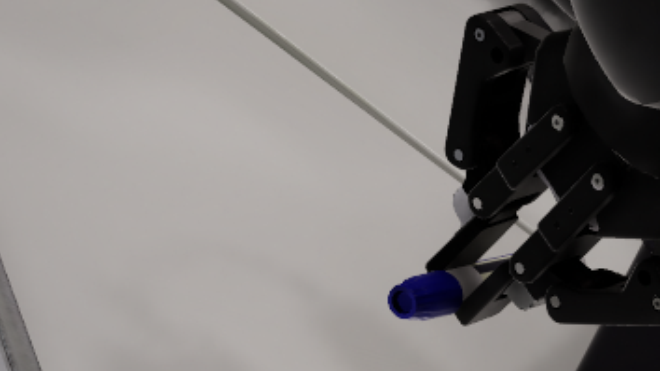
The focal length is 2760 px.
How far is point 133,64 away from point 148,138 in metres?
0.078

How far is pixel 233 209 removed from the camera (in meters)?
1.284

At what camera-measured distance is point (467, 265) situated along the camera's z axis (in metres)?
1.033

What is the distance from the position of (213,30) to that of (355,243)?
19.9 centimetres

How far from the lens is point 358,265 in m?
1.289

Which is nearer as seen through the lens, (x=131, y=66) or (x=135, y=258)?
(x=135, y=258)

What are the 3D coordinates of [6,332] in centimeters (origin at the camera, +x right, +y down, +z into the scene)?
(-12.6, 5.7, 107.4)

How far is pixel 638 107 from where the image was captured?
2.953ft

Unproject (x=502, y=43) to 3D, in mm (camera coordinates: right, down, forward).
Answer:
(61, -50, 969)

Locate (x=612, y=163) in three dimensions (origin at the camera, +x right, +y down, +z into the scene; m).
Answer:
(0.097, -0.008, 0.946)

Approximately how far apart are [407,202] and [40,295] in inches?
11.20

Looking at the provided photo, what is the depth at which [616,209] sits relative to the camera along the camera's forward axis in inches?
37.44

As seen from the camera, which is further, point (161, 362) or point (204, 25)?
point (204, 25)

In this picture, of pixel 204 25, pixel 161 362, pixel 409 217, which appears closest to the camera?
pixel 161 362

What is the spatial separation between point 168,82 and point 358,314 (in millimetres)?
194

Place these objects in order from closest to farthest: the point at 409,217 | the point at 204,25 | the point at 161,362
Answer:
the point at 161,362
the point at 409,217
the point at 204,25

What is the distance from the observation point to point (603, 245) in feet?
4.692

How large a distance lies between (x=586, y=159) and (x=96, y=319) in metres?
0.271

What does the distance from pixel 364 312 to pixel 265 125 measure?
164 mm

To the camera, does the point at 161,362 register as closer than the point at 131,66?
Yes

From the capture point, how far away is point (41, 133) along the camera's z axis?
1269 mm

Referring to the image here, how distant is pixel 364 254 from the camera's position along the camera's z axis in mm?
1301

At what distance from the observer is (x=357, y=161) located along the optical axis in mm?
1390
